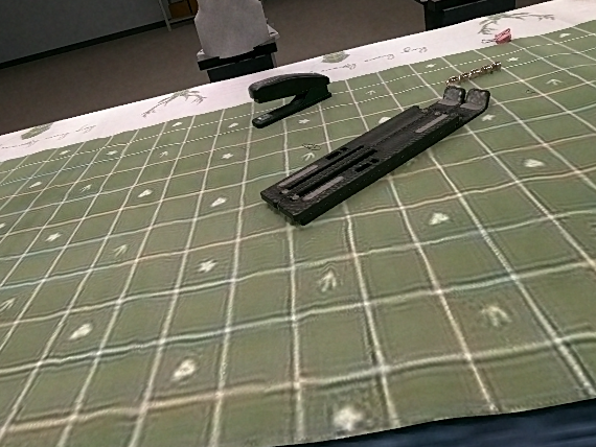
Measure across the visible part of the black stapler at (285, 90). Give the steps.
True size ≈ 5.5 cm
Edges: (279, 75), (295, 112)
Size in the image = √((295 − 279)² + (112 − 75)²) = 40 px
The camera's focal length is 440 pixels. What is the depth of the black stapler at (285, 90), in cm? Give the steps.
Depth = focal length × true size / size in the image = 440 × 5.5 / 40 = 60.5 cm
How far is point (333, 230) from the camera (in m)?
0.372
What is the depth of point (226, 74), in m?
0.937
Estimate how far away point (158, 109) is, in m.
0.776
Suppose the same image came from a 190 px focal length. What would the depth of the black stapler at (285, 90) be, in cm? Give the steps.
Depth = focal length × true size / size in the image = 190 × 5.5 / 40 = 26.1 cm
